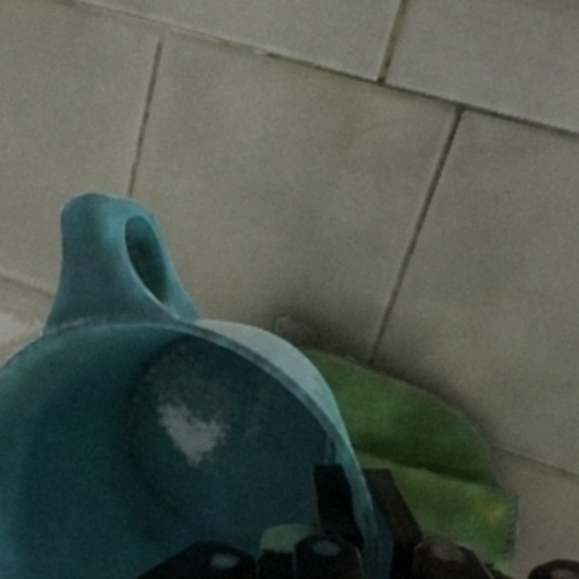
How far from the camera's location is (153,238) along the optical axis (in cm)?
16.0

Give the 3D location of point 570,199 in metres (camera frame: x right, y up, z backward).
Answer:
(0.094, 0.028, -0.257)

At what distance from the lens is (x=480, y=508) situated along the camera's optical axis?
23.6cm

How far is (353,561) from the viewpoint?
11.5 cm

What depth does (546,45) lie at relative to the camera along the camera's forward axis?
248mm

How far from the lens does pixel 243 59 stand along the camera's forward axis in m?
0.27

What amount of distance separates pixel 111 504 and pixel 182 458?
0.03 metres

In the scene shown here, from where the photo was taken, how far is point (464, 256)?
0.871ft

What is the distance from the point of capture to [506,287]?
264 mm

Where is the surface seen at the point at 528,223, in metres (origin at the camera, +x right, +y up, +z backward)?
(0.082, 0.021, -0.260)

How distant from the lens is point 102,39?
0.913 feet

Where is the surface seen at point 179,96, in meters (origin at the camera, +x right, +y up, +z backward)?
(-0.043, 0.071, -0.276)

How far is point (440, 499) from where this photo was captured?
0.24 meters

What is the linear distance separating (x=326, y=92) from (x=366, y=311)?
0.264 ft
